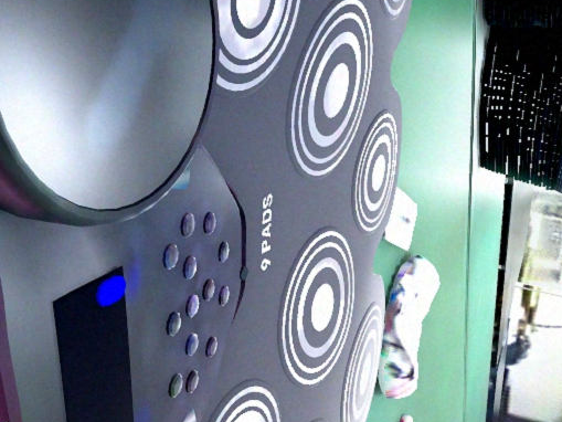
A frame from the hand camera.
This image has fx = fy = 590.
Out of the spot at pixel (177, 412) and the white crumpled packet seen at (425, 281), closest to the camera is the spot at pixel (177, 412).
Along the optical axis, the spot at pixel (467, 78) is offset behind the spot at pixel (301, 151) by 0.445 m.
The spot at pixel (372, 371) appears at a camera distance of 0.444 m.
